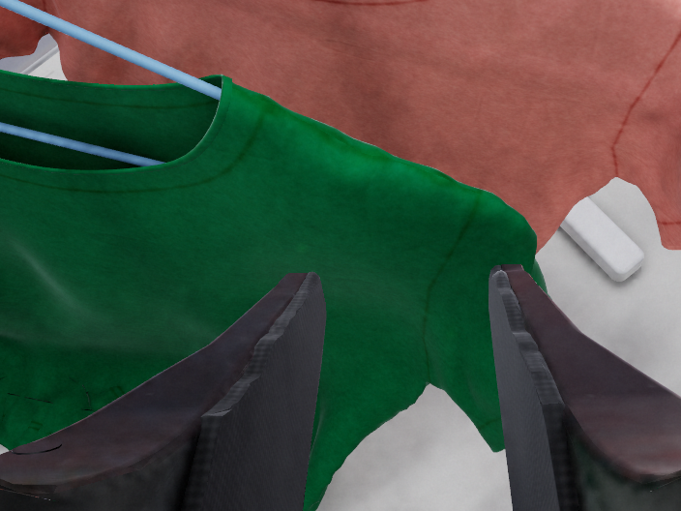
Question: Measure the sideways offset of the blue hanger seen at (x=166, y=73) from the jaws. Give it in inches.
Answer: 3.2 inches to the left

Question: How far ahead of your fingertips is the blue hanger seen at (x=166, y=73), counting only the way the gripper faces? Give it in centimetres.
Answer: 13.6 centimetres

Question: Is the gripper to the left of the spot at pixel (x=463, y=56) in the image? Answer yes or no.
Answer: yes

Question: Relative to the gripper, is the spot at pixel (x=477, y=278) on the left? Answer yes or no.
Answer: no

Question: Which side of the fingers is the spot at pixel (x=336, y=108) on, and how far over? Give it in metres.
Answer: 0.048 metres to the left

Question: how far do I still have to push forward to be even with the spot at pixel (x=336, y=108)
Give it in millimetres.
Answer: 284 millimetres

